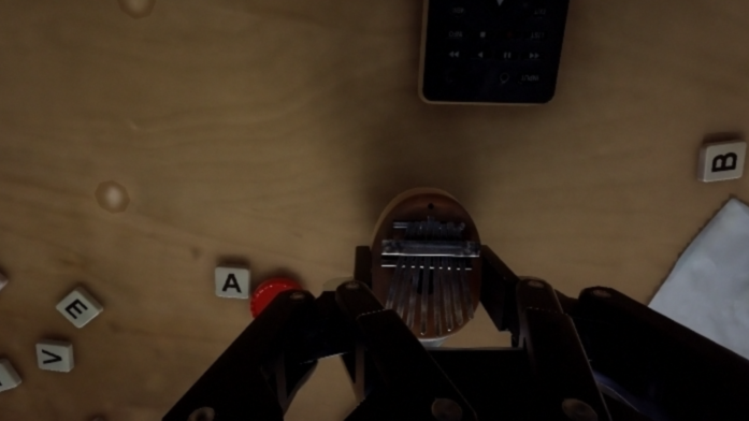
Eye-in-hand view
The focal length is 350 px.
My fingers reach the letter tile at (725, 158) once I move 15 cm right, 5 cm up and 1 cm forward.
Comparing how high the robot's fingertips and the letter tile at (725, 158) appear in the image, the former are lower.
